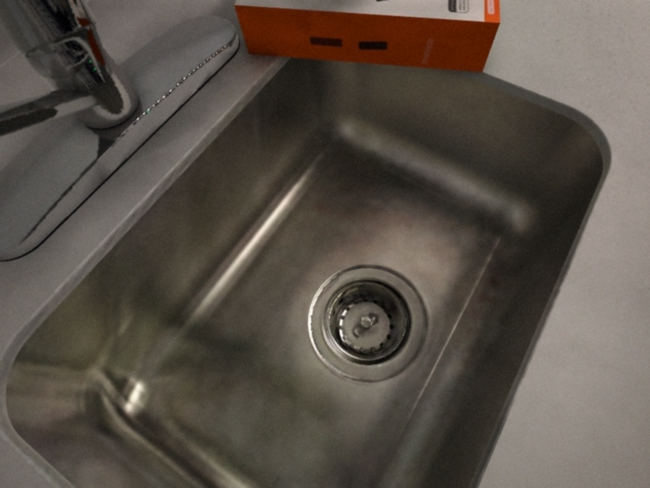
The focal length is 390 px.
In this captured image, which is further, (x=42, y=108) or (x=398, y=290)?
(x=398, y=290)

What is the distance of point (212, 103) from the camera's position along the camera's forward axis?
31.3 centimetres

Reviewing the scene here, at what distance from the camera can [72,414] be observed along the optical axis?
305 millimetres

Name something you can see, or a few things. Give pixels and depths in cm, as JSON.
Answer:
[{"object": "sink drain strainer", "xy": [365, 332], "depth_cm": 40.7}, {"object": "tap", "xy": [65, 148], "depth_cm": 27.9}, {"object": "faucet", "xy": [60, 27], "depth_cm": 22.7}]

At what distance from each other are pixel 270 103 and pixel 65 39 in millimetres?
161

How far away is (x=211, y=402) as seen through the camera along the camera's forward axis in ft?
1.191

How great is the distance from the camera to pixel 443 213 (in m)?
0.425

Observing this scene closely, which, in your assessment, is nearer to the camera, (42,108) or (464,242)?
(42,108)

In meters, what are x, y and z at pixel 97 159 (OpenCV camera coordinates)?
(-0.155, -0.058, 0.275)

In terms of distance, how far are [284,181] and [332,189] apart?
0.182 ft

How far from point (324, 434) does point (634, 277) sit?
268 millimetres

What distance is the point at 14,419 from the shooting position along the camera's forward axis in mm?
253

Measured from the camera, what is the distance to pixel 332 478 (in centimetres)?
32.9

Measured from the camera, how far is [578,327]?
0.717 feet

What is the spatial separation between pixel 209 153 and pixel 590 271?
11.37 inches

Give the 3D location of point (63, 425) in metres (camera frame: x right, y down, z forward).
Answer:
(-0.185, 0.130, 0.288)

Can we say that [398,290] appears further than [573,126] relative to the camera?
Yes

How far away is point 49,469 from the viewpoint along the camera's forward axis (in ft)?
0.717
